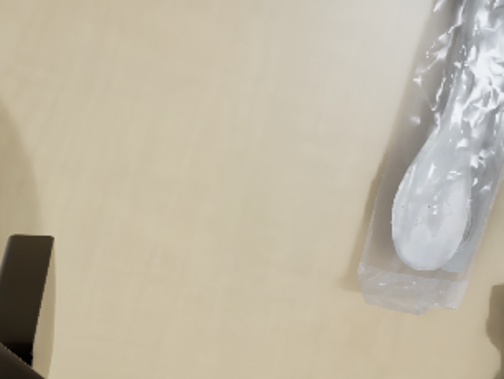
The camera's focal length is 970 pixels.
How far the fingers are from the plastic cutlery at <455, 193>? approx 0.241 m
Tell me the along-axis distance from the gripper's tips to the point at <359, 203>. Roughly 0.220 m.
What is the Euclidean distance from the gripper fingertips to the point at <264, 333>? About 0.253 m.
i need the depth for the point at <364, 238> 0.410 m.
Checking alignment with the point at <359, 203>: does the arm go left or right? My answer: right.
